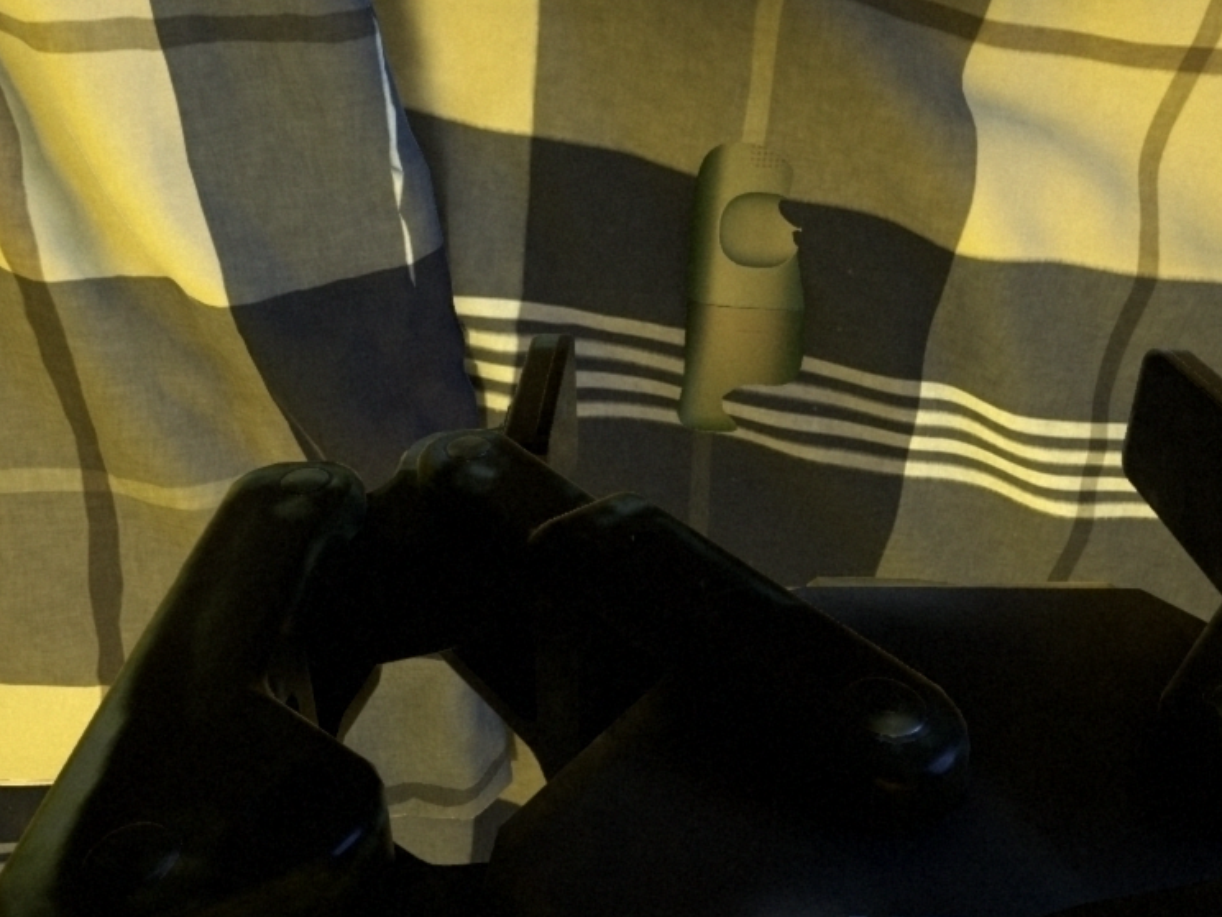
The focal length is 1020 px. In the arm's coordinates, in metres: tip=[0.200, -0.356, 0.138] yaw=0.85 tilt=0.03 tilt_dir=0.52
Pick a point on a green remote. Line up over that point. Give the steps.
Green remote: pixel (758, 301)
Going straight down, the gripper lands at: (739, 134)
Offset right in the image ≈ 0.010 m
Offset up in the image ≈ -0.059 m
Image right, in the arm's axes = (cos(yaw), sin(yaw)) = (cos(0.85), sin(0.85)) = (0.660, 0.751)
Image up, in the arm's axes = (-sin(yaw), cos(yaw)) = (-0.751, 0.660)
Move = offset right × image right + offset up × image up = 0.010 × (0.660, 0.751) + (-0.059) × (-0.751, 0.660) = (0.051, -0.031) m
Goal = tip + move = (0.200, -0.356) + (0.051, -0.031) = (0.251, -0.387) m
Distance to move = √(0.051² + (-0.031)²) = 0.060 m
Lined up already (within 0.02 m)? 0.060 ≥ 0.02, so no
